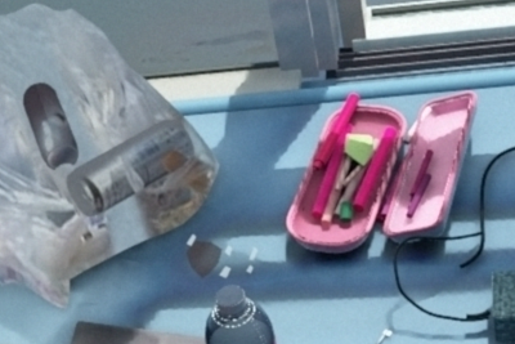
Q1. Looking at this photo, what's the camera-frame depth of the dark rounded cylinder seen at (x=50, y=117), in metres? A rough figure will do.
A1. 1.8

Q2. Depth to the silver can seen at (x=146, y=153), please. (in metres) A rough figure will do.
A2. 1.8

